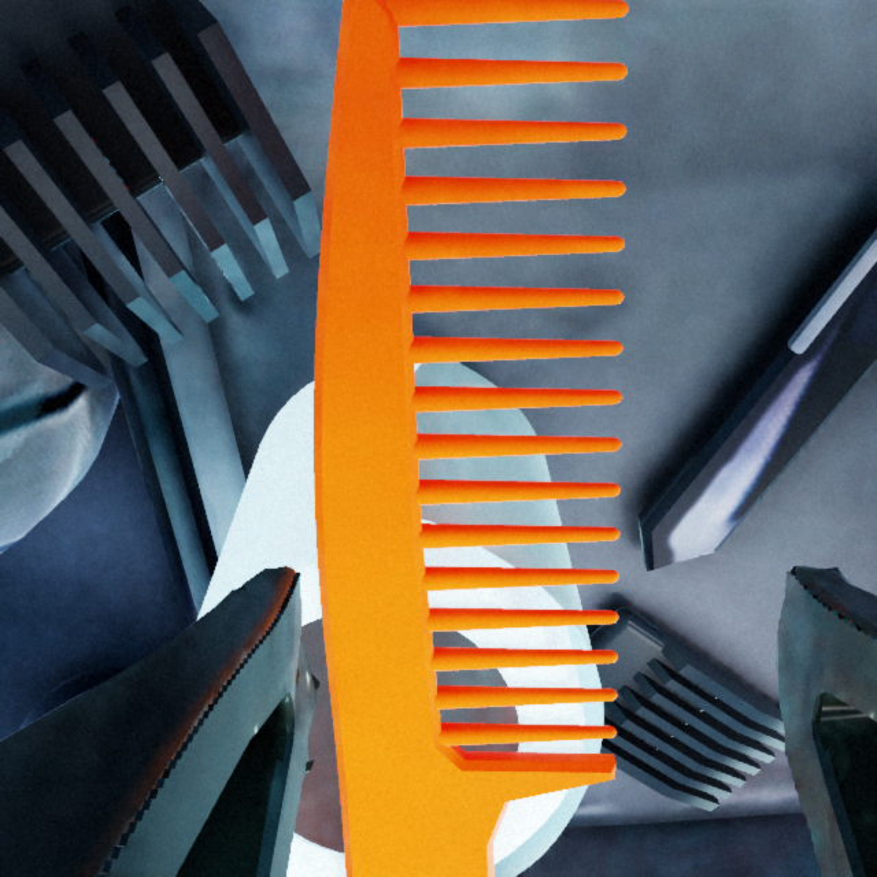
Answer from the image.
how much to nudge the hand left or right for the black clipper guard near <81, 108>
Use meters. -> Left: 0.061 m
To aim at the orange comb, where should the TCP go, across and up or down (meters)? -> Left: 0.020 m; up: 0.003 m
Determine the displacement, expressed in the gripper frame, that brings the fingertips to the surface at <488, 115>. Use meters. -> Left: 0.002 m; up: 0.032 m; forward: 0.116 m
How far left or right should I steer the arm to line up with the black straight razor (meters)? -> Right: 0.053 m
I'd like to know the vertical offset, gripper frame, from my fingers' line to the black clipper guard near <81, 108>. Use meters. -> Up: 0.043 m
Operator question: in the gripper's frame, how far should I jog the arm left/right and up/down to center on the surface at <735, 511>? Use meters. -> Right: 0.054 m; down: 0.051 m
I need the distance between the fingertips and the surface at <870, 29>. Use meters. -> About 0.144 m
